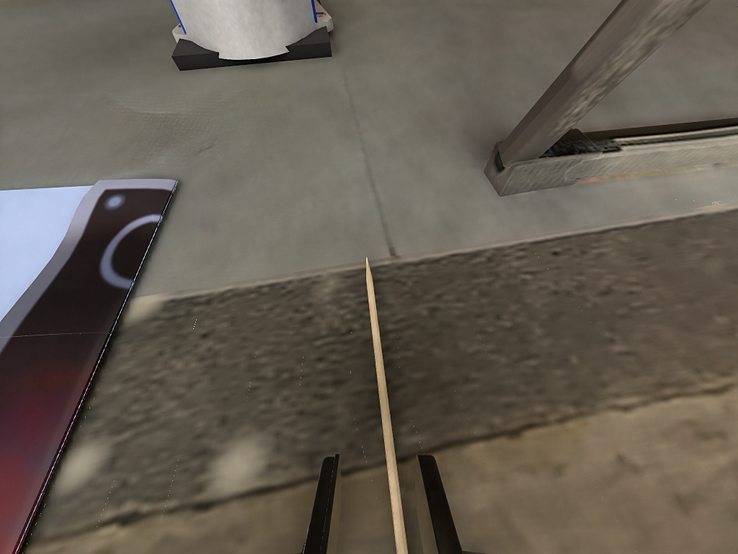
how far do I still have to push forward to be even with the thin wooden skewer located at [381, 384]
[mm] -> 27 mm along the approach axis.
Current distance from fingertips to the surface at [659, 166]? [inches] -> 10.5 in away.
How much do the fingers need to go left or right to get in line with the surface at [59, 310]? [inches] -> Probably 6.7 in to the left.
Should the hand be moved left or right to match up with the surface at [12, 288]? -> Left!
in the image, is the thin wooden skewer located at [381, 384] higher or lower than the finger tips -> The thin wooden skewer located at [381, 384] is higher in the image.
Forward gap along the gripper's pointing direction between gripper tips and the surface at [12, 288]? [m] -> About 0.060 m, forward only.
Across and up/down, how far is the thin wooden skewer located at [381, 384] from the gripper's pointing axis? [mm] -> Move 3 mm to the right and 19 mm up.
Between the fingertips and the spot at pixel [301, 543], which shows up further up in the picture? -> The fingertips are further up in the picture.
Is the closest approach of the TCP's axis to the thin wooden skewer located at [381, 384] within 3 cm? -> yes
